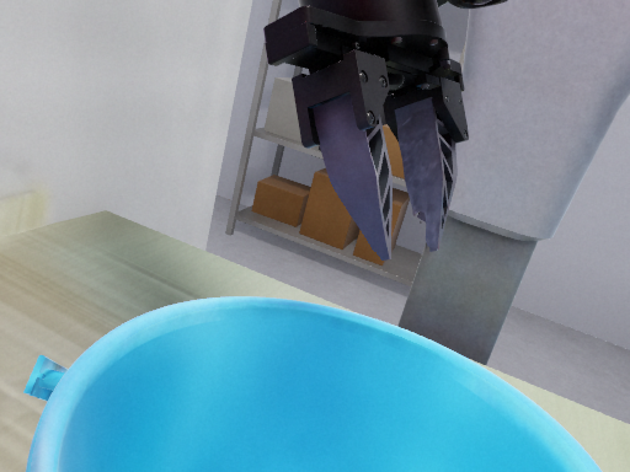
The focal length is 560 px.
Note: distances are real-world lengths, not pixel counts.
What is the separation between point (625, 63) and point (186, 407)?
52.4 centimetres

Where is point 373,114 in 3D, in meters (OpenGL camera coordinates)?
(0.025, 0.051, -0.238)

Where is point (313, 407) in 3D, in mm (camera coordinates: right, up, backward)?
(-1, -94, -309)

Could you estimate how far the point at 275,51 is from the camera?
23.3 centimetres

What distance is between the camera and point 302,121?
255 millimetres

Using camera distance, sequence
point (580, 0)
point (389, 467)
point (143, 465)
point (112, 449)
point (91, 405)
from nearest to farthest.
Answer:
point (91, 405), point (112, 449), point (143, 465), point (389, 467), point (580, 0)

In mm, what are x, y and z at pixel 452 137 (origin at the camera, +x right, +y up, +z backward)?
(74, 54, -306)

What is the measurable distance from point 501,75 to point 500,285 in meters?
0.240

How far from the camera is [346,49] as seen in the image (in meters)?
0.243

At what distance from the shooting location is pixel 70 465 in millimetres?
197

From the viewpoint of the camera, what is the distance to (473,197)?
2.090 ft

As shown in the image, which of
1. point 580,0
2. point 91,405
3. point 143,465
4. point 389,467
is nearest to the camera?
point 91,405

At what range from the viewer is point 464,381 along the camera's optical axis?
27.7cm

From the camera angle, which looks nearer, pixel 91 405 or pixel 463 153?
pixel 91 405

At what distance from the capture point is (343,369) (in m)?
0.303

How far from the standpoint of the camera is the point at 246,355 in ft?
0.958

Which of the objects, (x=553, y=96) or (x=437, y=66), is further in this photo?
(x=553, y=96)

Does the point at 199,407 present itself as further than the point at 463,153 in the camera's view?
No

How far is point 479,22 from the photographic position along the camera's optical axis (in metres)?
0.596

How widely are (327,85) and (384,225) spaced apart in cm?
6.6

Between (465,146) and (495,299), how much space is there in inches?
7.34

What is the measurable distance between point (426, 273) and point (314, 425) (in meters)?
0.411

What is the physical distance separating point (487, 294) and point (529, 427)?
44.0cm
